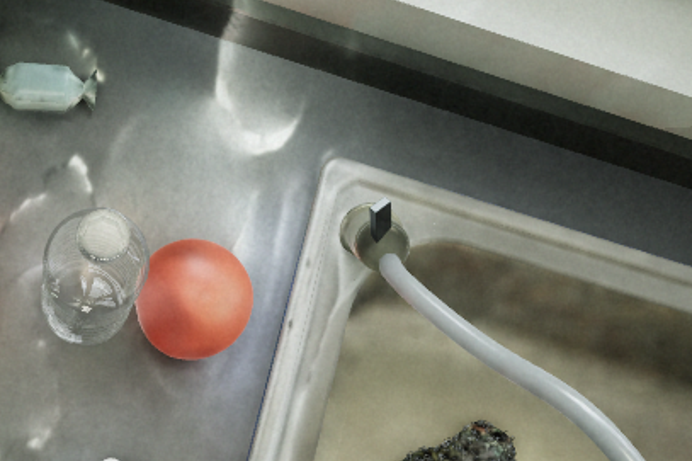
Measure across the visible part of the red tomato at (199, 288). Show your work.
Real size ~ 8.1 cm
Edge pixels: (176, 356), (215, 243)
Apparent size = sqrt((215 - 176)**2 + (356 - 243)**2) = 120 px
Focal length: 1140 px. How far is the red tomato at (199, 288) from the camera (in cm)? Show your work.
Distance from the camera = focal length * real size / apparent size = 1140 * 8.1 / 120 = 77.0 cm
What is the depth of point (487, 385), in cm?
100.2
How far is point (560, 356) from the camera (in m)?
1.004
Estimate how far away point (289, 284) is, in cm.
82.9
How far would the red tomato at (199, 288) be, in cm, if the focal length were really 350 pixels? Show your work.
Distance from the camera = focal length * real size / apparent size = 350 * 8.1 / 120 = 23.6 cm
